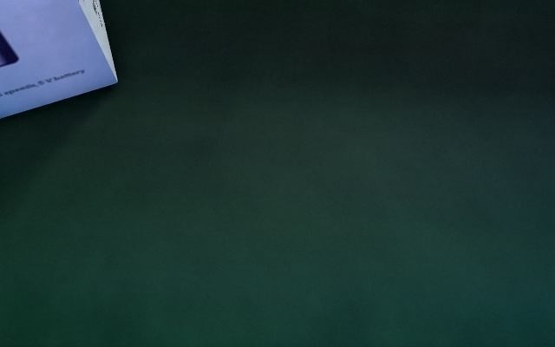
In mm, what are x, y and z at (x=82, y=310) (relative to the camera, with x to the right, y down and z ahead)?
(-60, 43, 189)

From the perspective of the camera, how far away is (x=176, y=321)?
0.189 m

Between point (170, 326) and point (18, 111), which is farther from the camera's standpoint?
point (18, 111)

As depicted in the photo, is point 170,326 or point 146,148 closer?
point 170,326

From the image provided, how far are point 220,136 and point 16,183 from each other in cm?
7.0

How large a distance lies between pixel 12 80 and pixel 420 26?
0.496 feet

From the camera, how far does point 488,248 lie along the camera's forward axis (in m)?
0.204

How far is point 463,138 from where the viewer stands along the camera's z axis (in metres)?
0.221

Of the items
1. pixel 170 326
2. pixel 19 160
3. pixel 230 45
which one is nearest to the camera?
pixel 170 326

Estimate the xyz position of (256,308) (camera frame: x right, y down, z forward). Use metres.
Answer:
(-0.007, 0.042, 0.192)

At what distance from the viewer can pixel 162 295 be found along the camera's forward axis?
19.2cm

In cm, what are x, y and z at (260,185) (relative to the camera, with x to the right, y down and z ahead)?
(-0.6, 0.4, 20.9)

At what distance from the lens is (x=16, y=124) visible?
0.215m

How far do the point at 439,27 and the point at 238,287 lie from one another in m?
0.130

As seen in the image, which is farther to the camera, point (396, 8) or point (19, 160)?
point (396, 8)

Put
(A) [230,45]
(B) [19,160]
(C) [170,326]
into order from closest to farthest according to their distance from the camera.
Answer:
(C) [170,326], (B) [19,160], (A) [230,45]

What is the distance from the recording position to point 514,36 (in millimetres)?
241

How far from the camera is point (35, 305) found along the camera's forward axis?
189 millimetres

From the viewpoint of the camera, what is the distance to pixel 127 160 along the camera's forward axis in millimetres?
211

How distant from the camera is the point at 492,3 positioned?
0.247m

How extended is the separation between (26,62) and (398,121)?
128mm

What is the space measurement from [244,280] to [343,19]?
111 mm
